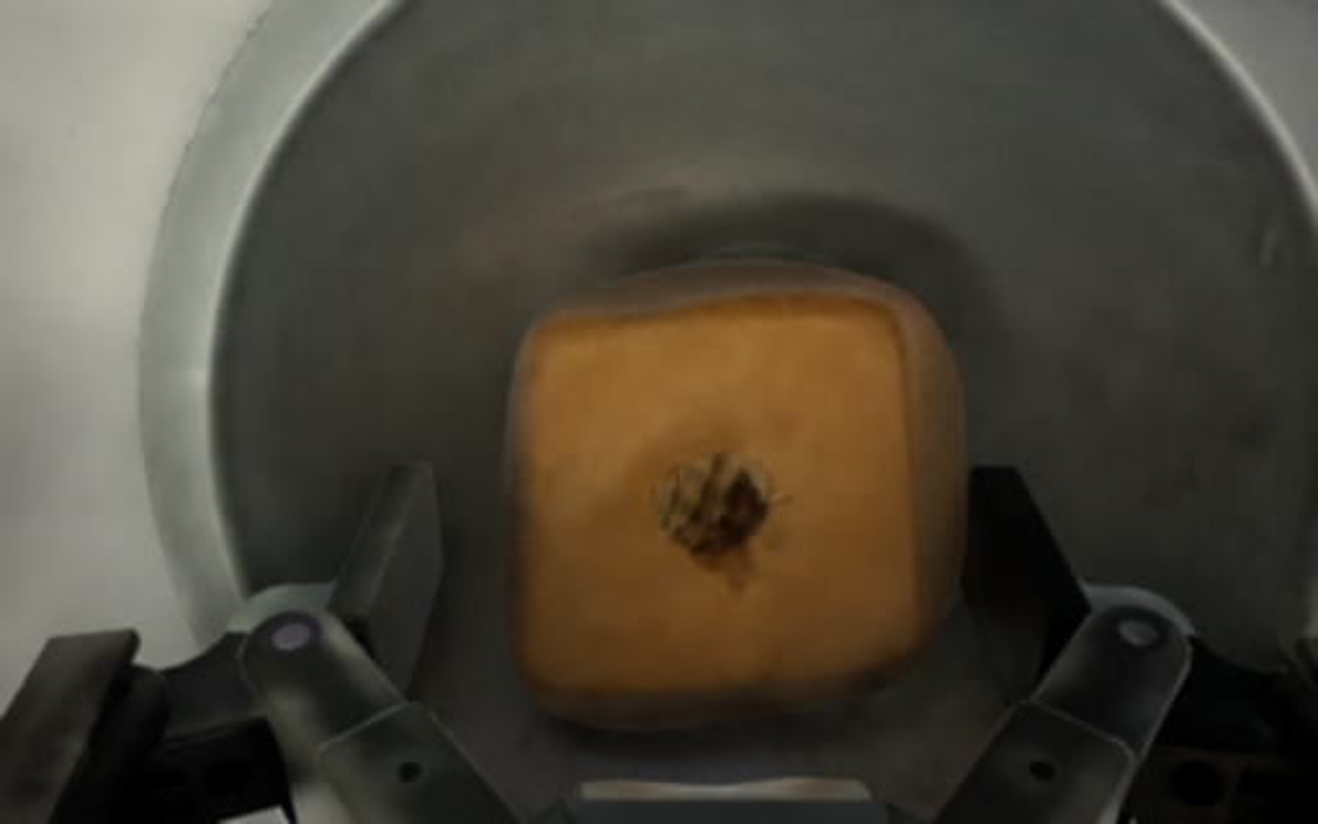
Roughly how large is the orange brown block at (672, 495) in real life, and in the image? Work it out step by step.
Physical size: about 6.7 cm
Opposite edges: (504, 495), (967, 495)
Size in pixels = 967 - 504 = 463 px
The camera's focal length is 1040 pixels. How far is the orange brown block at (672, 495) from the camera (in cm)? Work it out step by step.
Distance = focal length * physical size / size in pixels = 1040 * 6.7 / 463 = 15.0 cm
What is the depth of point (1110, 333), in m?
0.162
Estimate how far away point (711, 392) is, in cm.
14.1
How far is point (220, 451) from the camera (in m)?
0.143
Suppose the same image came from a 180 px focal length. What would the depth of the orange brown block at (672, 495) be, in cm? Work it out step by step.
Distance = focal length * physical size / size in pixels = 180 * 6.7 / 463 = 2.6 cm
